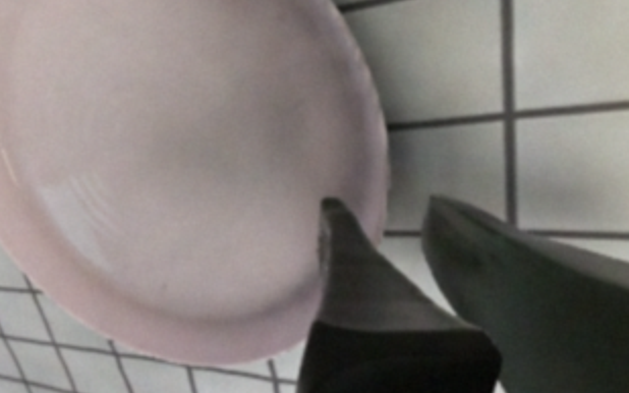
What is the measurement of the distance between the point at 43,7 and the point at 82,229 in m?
0.10

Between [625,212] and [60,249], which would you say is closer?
[625,212]

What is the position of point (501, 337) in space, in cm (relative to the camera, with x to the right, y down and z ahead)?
(3.9, 3.0, 10.5)

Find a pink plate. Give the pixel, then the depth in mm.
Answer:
(174, 35), 130 mm

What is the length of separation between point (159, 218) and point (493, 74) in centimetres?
13.4

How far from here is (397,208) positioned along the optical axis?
149 mm

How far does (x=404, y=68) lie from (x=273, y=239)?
0.08m

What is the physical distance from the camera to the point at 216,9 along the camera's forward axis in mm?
124

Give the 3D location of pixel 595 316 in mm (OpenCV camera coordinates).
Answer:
(44, 19, 81)

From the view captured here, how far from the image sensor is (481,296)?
11.0cm

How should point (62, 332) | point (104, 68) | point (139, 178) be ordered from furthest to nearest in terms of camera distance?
point (62, 332), point (139, 178), point (104, 68)

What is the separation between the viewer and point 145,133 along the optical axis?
15.1cm

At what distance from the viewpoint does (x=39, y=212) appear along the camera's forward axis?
0.600ft

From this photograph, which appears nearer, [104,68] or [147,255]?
[104,68]

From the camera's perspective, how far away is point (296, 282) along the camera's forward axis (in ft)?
0.56

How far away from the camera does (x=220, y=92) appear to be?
0.14 meters

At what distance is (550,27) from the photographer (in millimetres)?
116
